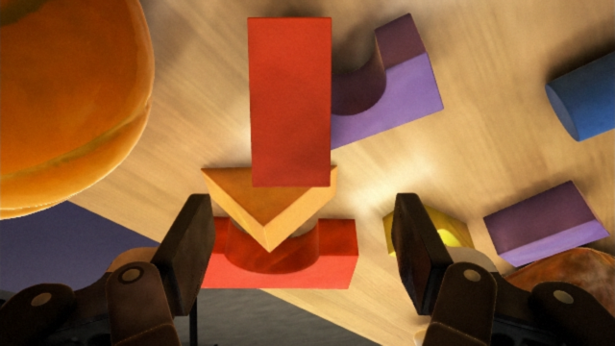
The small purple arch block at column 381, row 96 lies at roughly 17.3 cm from the camera.
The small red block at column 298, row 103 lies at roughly 15.6 cm from the camera.
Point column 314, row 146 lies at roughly 16.0 cm from the camera.
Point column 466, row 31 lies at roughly 18.7 cm from the camera.
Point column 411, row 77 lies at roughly 16.4 cm from the camera.
